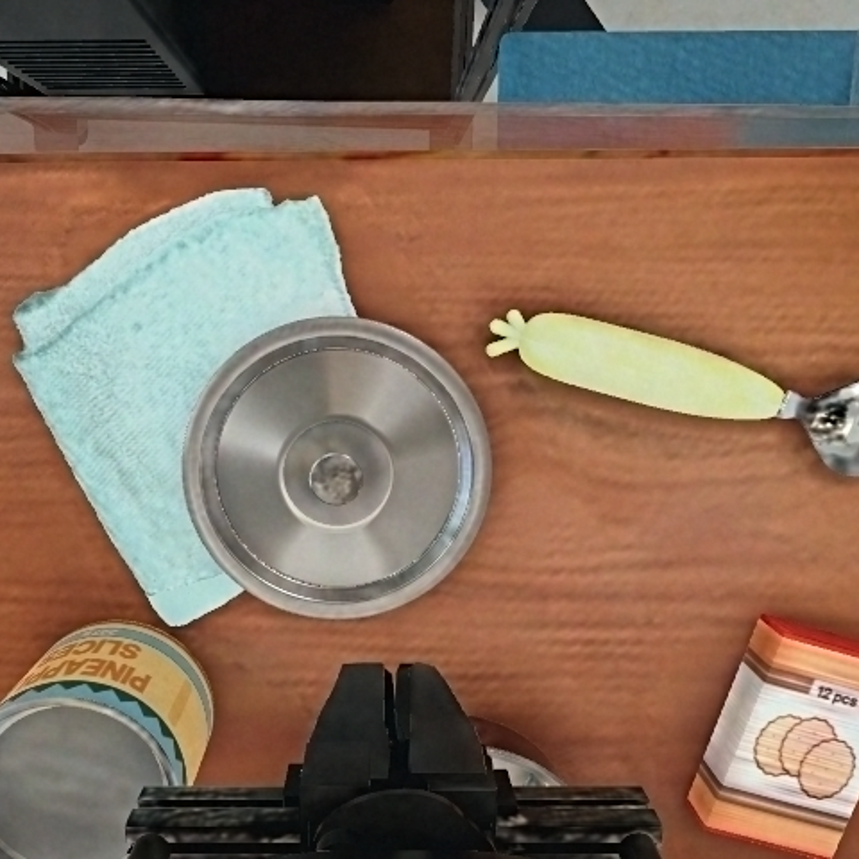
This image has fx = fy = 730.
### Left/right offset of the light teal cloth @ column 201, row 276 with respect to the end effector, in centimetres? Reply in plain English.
From here, 5.9cm to the left.

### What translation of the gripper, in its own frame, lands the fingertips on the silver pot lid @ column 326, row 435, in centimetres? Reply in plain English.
Move the gripper 2.0cm to the left, 5.7cm up and 6.1cm forward.

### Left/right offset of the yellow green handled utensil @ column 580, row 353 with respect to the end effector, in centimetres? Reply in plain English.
From here, 5.7cm to the right.

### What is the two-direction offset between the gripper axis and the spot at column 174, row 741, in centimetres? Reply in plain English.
The in-plane displacement from the gripper axis to the spot at column 174, row 741 amounts to 6.4cm to the left and 3.0cm down.

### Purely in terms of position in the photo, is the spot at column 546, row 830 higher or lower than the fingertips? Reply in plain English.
In the photo, the spot at column 546, row 830 appears lower than the fingertips.

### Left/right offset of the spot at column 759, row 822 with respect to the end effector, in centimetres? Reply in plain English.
From here, 12.8cm to the right.

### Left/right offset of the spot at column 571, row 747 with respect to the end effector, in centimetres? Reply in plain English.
From here, 6.7cm to the right.

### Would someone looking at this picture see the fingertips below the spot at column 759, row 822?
No.

